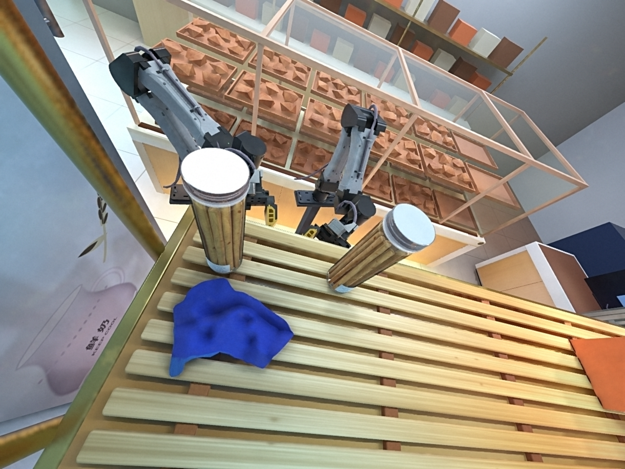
Query: How far back is pixel 116,251 relative to the breadstick container at 356,263, as seen by the camera? Write numbers in words.
Result: fourteen inches
Query: From where this photo was taken, how far away is the blue cloth at 219,326? Write numbers in words.
Result: ten inches
Query: If I'm looking through this camera, how far away is pixel 161,142? Write numbers in words.
Result: fifty-one inches
Query: Is pixel 424,415 further away from the camera than pixel 31,65? Reply YES or NO.
Result: YES
Query: Find out if pixel 434,320 is farther than 29 inches from the camera
Reply YES or NO.
Result: NO
Query: Is the gap between the camera and pixel 579,441 smaller than 6 inches? Reply YES or NO.
Result: NO
Query: What is the distance between the camera and pixel 159,313? Write numbers in words.
Result: twelve inches
